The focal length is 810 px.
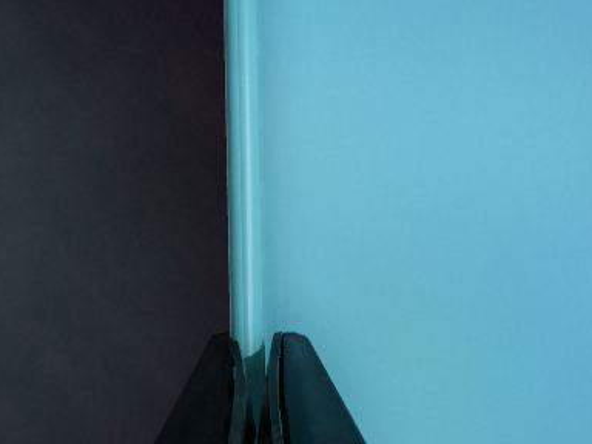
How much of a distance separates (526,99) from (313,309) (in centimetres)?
5.7

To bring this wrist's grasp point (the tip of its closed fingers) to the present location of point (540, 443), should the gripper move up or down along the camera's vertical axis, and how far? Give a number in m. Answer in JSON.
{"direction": "down", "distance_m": 0.018}

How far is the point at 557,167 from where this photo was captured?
145 mm

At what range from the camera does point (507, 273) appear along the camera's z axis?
0.137m

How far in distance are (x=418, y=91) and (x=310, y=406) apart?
0.065 metres

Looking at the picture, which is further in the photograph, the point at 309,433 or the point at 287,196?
the point at 287,196

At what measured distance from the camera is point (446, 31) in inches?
5.25

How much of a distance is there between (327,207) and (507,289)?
38mm

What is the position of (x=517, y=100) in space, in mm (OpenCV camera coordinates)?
(38, -21, 141)

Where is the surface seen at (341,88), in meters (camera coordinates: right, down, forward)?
(0.007, -0.020, 0.122)

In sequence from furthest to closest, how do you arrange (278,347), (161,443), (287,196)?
(287,196)
(278,347)
(161,443)

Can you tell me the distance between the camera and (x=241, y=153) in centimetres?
9.7

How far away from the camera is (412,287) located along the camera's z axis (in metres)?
0.126

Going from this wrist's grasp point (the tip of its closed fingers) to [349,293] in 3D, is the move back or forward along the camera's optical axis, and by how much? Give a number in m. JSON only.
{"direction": "forward", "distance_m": 0.019}

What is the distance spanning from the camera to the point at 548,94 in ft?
0.476

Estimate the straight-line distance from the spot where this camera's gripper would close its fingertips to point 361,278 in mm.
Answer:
27

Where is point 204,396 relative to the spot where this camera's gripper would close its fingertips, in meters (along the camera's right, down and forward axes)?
(-0.004, -0.001, -0.019)

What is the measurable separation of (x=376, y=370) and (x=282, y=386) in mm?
39

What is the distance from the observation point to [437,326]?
129 millimetres

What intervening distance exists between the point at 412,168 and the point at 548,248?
0.107ft

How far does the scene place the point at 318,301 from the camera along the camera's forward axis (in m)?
0.117

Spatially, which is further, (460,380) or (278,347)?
(460,380)

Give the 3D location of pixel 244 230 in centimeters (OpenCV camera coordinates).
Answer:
(-0.6, 0.1, 9.7)

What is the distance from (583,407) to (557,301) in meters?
0.020

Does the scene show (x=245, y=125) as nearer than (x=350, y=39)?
Yes

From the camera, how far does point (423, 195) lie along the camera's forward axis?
129 millimetres

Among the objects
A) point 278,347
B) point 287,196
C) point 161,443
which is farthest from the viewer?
point 287,196
